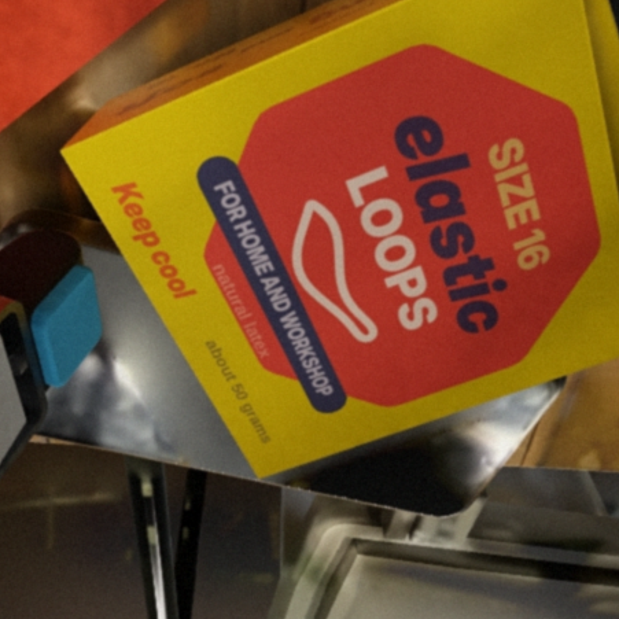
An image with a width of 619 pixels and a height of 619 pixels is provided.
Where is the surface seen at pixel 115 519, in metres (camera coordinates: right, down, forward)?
(-0.152, 0.164, 0.534)

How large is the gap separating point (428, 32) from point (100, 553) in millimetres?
554

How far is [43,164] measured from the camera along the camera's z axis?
6.37 inches

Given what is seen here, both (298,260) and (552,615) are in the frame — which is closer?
(298,260)

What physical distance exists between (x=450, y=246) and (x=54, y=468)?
0.449 meters

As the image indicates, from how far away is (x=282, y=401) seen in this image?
0.135 metres

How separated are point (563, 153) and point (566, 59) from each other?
0.015m

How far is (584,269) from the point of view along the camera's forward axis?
0.124m

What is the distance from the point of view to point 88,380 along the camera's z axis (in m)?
0.192

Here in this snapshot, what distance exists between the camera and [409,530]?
0.274 m

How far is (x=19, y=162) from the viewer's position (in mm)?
161

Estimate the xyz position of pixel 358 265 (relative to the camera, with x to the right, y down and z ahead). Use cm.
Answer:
(0.9, -0.8, 12.0)

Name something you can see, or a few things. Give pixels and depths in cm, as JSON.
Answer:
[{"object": "yellow rubber band box", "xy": [446, 148], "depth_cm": 11.0}]

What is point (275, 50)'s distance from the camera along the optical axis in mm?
105

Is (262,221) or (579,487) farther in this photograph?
(579,487)

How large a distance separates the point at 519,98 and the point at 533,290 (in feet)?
0.119

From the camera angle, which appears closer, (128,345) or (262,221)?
(262,221)

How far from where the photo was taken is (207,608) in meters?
0.617
